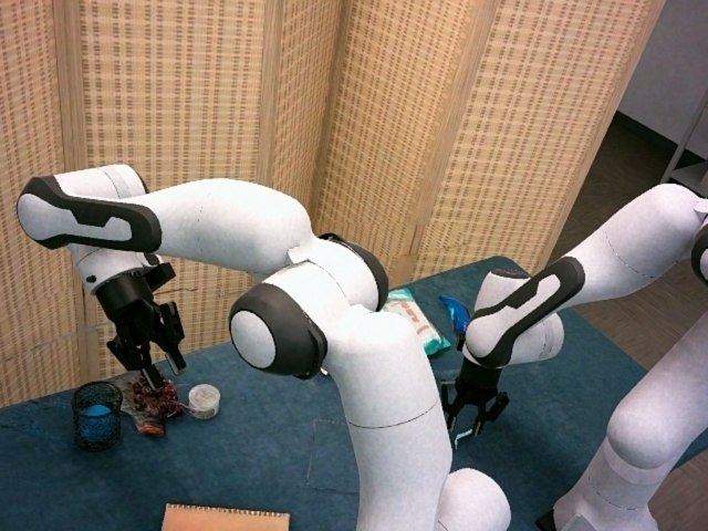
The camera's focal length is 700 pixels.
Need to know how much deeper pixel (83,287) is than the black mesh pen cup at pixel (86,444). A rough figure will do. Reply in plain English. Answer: 0.7 metres, approximately.
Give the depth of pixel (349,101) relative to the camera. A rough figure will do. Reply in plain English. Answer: Looks like 2.3 metres.
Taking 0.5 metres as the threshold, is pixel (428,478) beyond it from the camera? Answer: Yep
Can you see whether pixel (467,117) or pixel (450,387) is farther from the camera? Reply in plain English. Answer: The more distant is pixel (467,117).
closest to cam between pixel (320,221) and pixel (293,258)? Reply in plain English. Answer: Pixel (293,258) is closest.
